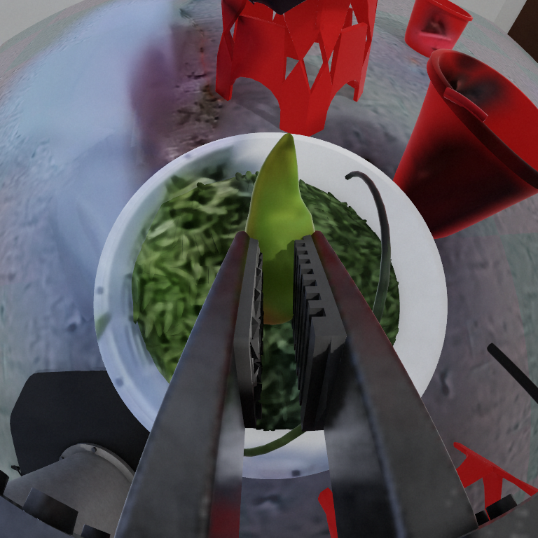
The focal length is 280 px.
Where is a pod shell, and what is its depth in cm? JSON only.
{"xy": [276, 197], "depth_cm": 5.9}
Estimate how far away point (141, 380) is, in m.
0.265
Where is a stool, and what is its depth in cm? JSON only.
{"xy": [299, 104], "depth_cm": 56.1}
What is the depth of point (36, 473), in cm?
23.1
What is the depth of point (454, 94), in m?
0.243
